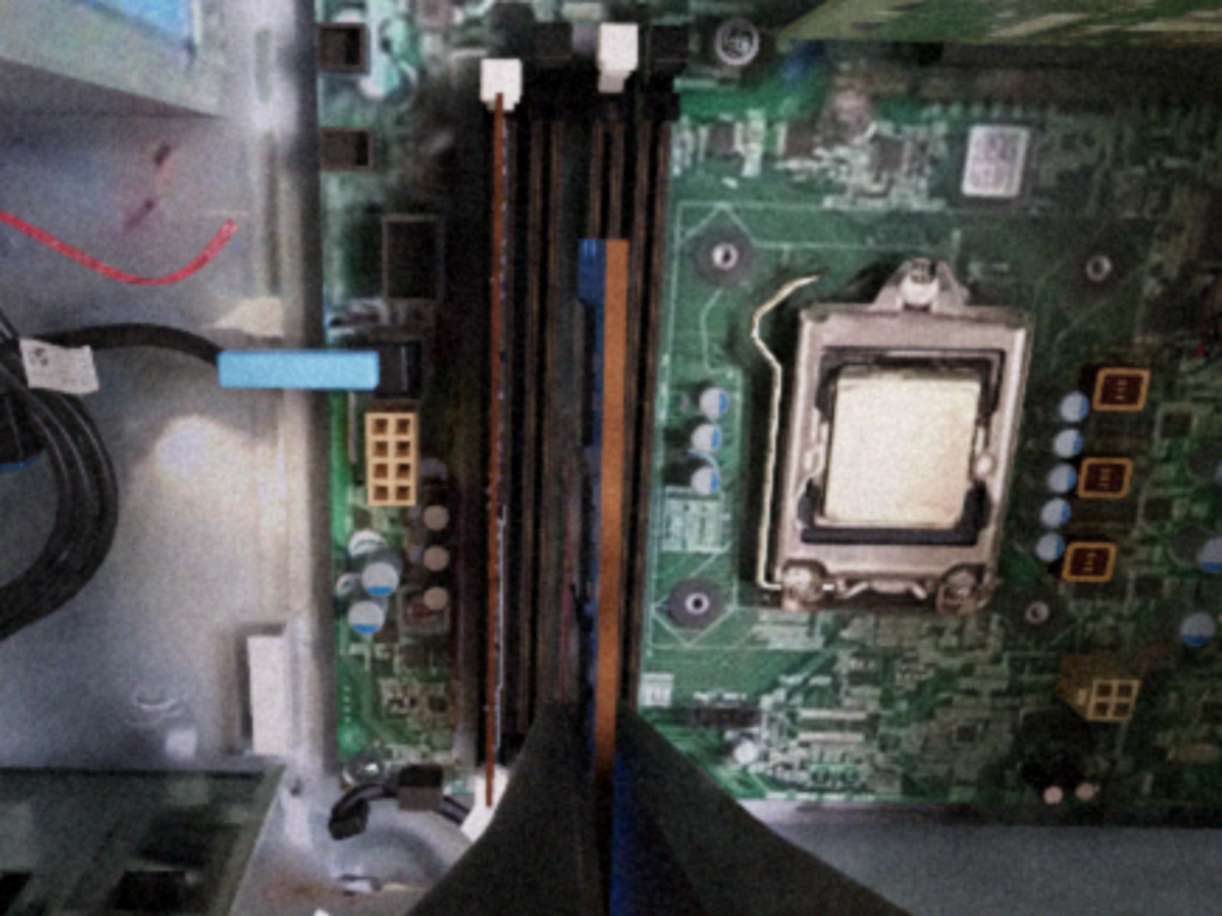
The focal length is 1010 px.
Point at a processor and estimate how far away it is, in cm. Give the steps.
Pixel: (934, 403)
Edge pixels: (892, 528), (909, 351)
Apparent size = √((909 - 892)² + (528 - 351)²) = 178 px
Physical size ≈ 3.6 cm
Depth = focal length · physical size / apparent size = 1010 · 3.6 / 178 = 20.4 cm
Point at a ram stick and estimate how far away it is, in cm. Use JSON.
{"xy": [594, 330], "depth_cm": 7.9}
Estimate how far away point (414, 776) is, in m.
0.23
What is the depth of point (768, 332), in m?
0.21
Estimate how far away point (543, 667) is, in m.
0.22
